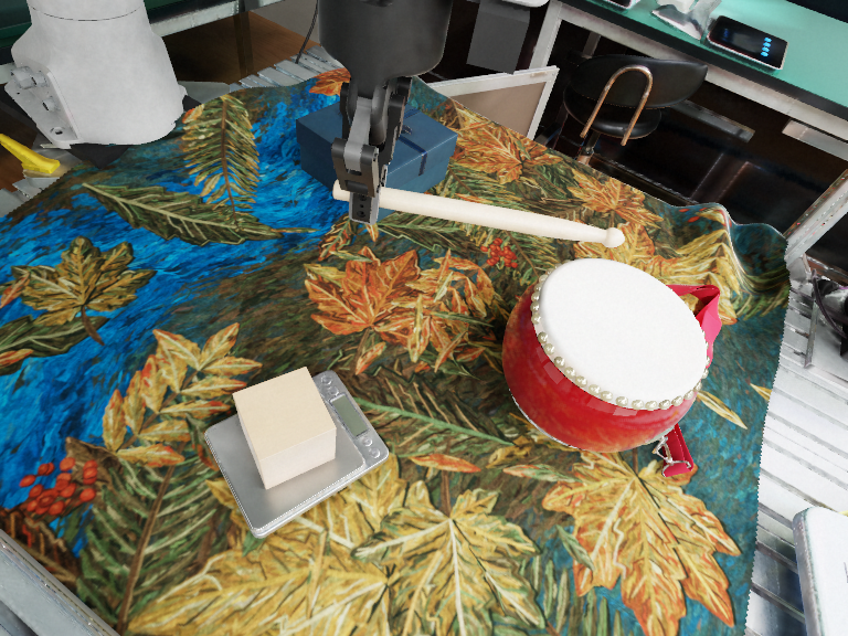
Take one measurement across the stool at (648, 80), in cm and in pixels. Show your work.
Physical span: about 33.8 cm
Endpoints: (575, 118), (690, 60)
Span in pixels = sqrt((690 - 575)^2 + (118 - 60)^2) = 129 px
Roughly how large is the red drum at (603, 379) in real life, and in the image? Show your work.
Physical span: about 18.2 cm
Endpoints: (581, 449), (638, 269)
Span in pixels = sqrt((638 - 581)^2 + (449 - 269)^2) = 189 px
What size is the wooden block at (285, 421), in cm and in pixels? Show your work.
Physical span: about 8.2 cm
Endpoints: (270, 380), (305, 471)
Span in pixels = sqrt((305 - 270)^2 + (471 - 380)^2) = 97 px
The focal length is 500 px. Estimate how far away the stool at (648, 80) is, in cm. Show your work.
Depth = focal length * physical span / span in pixels = 500 * 33.8 / 129 = 131.0 cm
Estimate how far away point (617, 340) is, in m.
0.430
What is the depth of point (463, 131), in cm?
80.5
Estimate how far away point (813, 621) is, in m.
0.387
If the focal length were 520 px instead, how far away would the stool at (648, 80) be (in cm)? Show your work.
Depth = focal length * physical span / span in pixels = 520 * 33.8 / 129 = 136.2 cm
